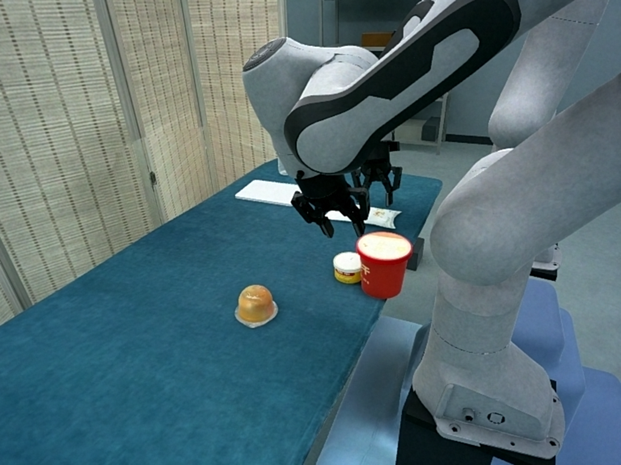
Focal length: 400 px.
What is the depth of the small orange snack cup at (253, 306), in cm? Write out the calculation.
Physical span: about 8.7 cm
Edge pixels: (236, 316), (271, 297)
Span in the image = sqrt((271 - 236)^2 + (316 - 297)^2) = 40 px
Depth = focal length * physical span / span in the image = 400 * 8.7 / 40 = 87.0 cm
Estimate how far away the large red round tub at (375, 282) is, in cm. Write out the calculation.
Physical span: about 9.1 cm
Edge pixels: (361, 276), (403, 280)
Span in the image = sqrt((403 - 361)^2 + (280 - 276)^2) = 42 px
Depth = focal length * physical span / span in the image = 400 * 9.1 / 42 = 86.7 cm
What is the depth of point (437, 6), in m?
0.352
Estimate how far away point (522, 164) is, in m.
0.408
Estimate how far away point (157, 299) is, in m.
0.912
